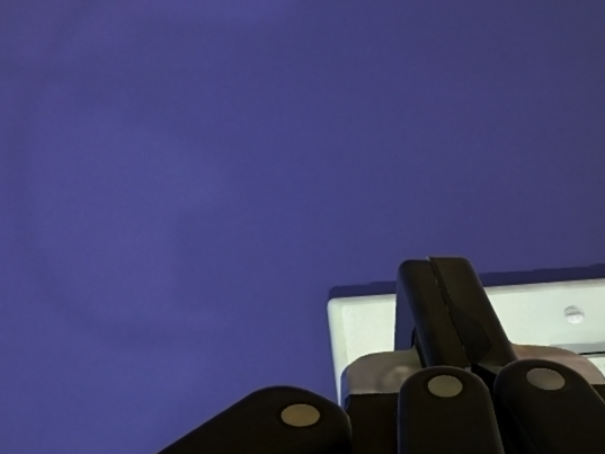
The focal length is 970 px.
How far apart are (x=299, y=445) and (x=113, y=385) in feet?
0.779

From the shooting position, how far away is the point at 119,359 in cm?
34.1

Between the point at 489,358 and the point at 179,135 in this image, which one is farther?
the point at 179,135

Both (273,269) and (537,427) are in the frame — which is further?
(273,269)

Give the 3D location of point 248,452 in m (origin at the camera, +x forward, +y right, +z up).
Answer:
(0.108, -0.006, -0.025)

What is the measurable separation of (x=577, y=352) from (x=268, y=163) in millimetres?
135

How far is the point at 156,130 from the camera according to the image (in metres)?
0.392

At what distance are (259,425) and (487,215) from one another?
0.275 meters

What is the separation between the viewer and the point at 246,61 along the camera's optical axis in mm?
412

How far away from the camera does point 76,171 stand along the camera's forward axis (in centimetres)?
38.1

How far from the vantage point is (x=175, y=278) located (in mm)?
358

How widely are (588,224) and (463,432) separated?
0.280 meters

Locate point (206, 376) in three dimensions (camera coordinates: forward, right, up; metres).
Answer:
(0.339, -0.033, -0.052)

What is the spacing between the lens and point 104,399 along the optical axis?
0.333 m

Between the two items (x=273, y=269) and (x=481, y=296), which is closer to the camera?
(x=481, y=296)

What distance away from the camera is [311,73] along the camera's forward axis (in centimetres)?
41.0

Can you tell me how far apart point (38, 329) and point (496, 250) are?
17.0 cm

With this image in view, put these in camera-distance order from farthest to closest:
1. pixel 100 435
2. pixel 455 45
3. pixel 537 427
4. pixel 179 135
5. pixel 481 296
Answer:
1. pixel 455 45
2. pixel 179 135
3. pixel 100 435
4. pixel 481 296
5. pixel 537 427

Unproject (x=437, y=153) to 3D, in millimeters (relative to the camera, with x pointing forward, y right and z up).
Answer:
(390, 54, 29)

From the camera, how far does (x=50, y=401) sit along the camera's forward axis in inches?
13.08

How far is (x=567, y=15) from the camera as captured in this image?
1.413ft

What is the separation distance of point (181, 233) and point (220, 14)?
0.113 meters

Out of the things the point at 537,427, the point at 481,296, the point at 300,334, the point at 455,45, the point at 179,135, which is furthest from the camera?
the point at 455,45
